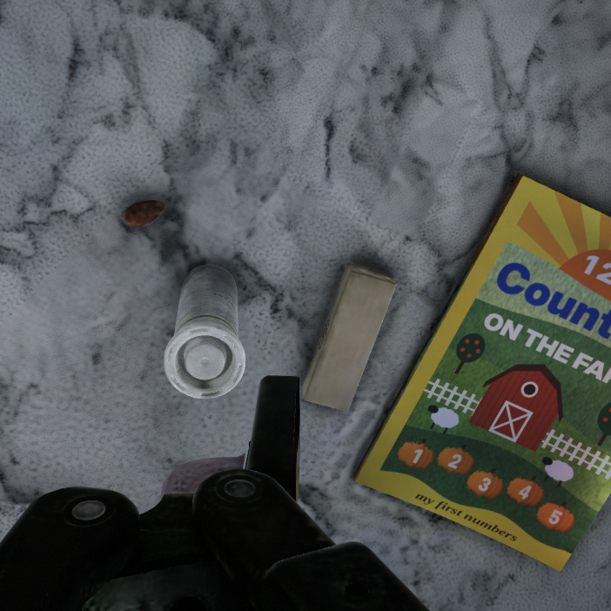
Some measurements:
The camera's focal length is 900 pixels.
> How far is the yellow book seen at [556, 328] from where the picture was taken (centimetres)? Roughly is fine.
Somewhere near 47 centimetres.
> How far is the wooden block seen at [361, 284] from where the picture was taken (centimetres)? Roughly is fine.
Somewhere near 45 centimetres.
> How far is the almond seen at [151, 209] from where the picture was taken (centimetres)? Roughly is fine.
Somewhere near 43 centimetres.
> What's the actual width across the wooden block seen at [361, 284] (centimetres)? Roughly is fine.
Maybe 3 centimetres.
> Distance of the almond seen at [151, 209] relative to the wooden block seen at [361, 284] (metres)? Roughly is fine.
That's roughly 0.11 metres.
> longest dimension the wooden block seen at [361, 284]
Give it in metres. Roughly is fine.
I'd say 0.08 metres.
